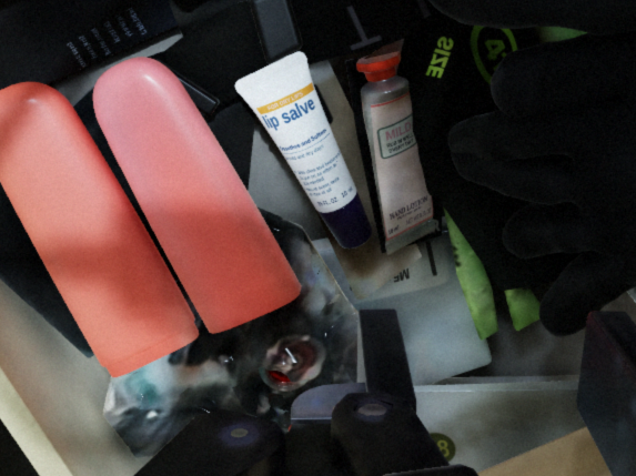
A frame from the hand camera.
- The red elongated case located at (48, 151) width?
(1) 1.6 in
(2) 2.7 in
- 1
- Say the depth of the red elongated case located at (48, 151).
(1) 4.3 in
(2) 13.0 in
(3) 2.5 in
(4) 7.5 in
- 2
- From this vantage point, how far off is the pink tube located at (409, 188)?
(1) 7.3 in
(2) 29.0 in
(3) 14.6 in
- 3
- Next, the distance between the pink tube located at (409, 188) and the red elongated case located at (48, 151).
(1) 2.1 in
(2) 3.4 in
(3) 5.6 in
- 3
